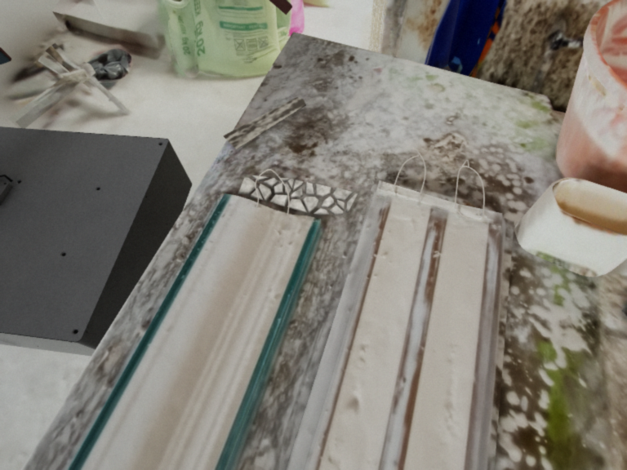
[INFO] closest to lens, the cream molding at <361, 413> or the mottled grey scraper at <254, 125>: The cream molding
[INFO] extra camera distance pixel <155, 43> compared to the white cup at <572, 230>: 52.8 inches
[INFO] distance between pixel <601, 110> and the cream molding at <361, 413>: 15.2 inches
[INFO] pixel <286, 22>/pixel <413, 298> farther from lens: Pixel <286, 22>
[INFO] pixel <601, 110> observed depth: 14.3 inches
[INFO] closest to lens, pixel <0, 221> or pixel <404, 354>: Pixel <404, 354>
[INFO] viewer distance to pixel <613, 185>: 16.0 inches
